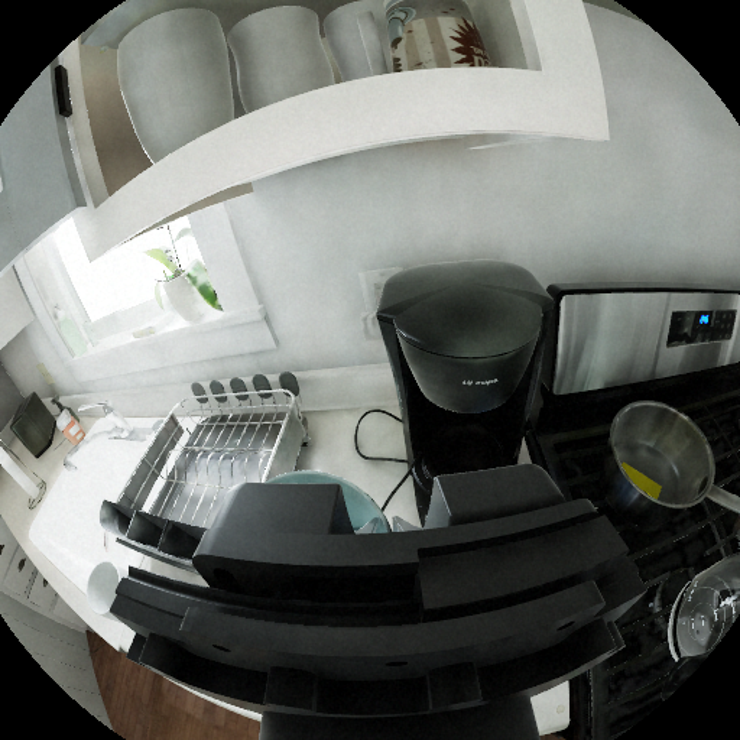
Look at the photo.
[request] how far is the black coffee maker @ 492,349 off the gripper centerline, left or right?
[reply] 9.6 cm to the right.
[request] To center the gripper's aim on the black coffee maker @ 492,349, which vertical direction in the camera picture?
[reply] Up.
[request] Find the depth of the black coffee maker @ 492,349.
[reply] Approx. 24.2 cm.
